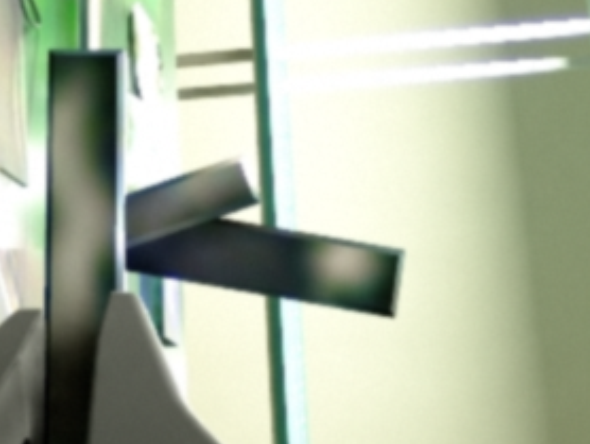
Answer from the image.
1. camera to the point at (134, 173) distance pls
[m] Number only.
0.943
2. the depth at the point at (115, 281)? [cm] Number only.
11.5
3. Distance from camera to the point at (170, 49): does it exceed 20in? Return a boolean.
True
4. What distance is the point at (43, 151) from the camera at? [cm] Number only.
72.4
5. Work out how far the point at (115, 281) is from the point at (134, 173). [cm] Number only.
84.0
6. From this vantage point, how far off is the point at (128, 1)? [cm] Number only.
103.7
